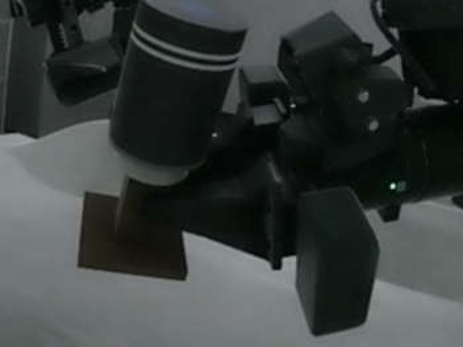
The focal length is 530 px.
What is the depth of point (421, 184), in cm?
27.6
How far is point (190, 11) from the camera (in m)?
0.23
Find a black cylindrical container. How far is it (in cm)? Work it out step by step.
Location: (180, 128)
Edge pixels: (122, 65), (224, 99)
Span in pixels = √((224 − 122)² + (99 − 65)²) = 108 px
Actual span ≈ 5.0 cm
Distance = focal length × actual span / span in pixels = 530 × 5.0 / 108 = 24.5 cm
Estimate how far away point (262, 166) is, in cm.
25.5
